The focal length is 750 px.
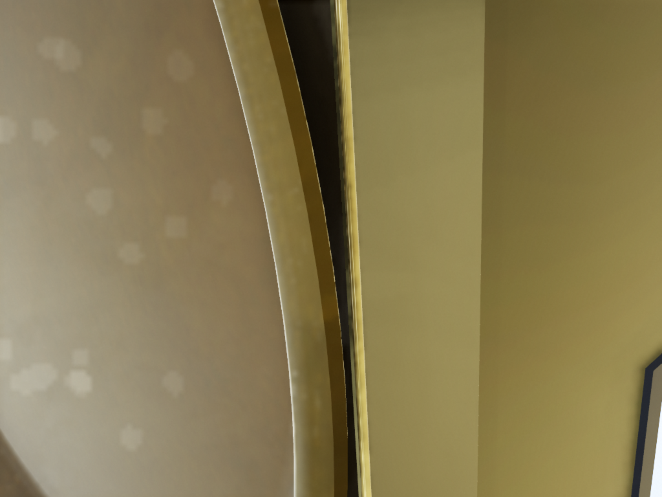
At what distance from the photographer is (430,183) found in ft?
0.459

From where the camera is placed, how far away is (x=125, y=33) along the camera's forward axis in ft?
0.497

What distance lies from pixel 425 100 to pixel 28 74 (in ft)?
0.366

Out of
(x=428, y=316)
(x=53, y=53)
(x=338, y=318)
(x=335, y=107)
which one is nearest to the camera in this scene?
(x=338, y=318)

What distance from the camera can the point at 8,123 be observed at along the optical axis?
0.691ft

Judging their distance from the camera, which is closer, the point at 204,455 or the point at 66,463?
the point at 204,455

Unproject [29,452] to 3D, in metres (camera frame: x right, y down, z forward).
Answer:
(-0.121, 0.082, 0.301)

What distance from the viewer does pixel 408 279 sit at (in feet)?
0.465

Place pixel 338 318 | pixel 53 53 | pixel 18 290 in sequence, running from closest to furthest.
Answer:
pixel 338 318
pixel 53 53
pixel 18 290

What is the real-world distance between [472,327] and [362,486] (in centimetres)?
4.1

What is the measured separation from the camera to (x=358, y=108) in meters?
0.122

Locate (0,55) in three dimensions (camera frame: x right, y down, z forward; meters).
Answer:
(-0.088, -0.051, 0.200)

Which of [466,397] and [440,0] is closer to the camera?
[440,0]

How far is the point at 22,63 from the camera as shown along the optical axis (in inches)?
7.54

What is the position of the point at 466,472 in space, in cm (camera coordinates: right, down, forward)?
(3.2, 5.2, 17.5)

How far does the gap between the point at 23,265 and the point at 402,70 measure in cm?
16.0

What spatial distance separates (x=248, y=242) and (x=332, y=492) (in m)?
0.052

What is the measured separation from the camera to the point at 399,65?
126 mm

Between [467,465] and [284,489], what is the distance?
4.4 centimetres

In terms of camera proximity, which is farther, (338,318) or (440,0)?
(440,0)

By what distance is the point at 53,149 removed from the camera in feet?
0.636

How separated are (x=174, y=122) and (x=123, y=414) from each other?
10.3cm

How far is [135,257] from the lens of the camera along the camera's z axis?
0.179 m
